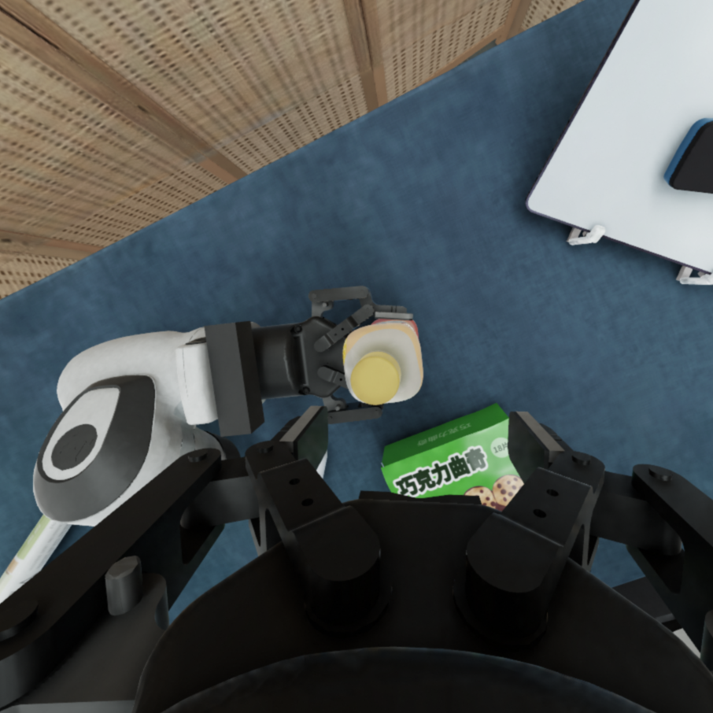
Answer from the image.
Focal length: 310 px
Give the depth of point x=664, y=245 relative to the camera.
34.1 centimetres.
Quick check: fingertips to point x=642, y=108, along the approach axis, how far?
16.4 centimetres.
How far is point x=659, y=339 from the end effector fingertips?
41.2 centimetres.
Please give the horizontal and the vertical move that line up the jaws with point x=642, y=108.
Right 19.8 centimetres, up 22.3 centimetres.
